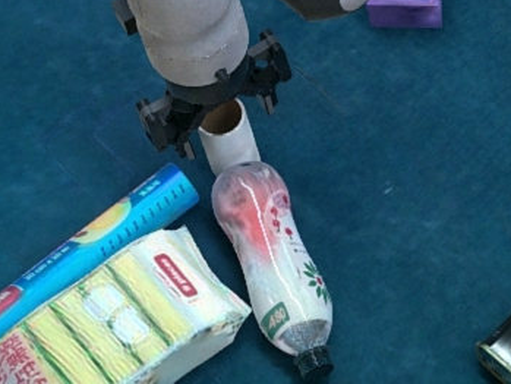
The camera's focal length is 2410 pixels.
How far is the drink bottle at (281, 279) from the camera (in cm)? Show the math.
True size ≈ 18.7 cm
Endpoints: (236, 164), (309, 350)
Size in pixels = √((309 - 236)² + (350 - 164)²) = 200 px
Depth = focal length × true size / size in pixels = 2410 × 18.7 / 200 = 225.3 cm
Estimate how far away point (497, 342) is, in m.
2.092
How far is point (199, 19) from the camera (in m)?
1.938
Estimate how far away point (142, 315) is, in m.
2.119
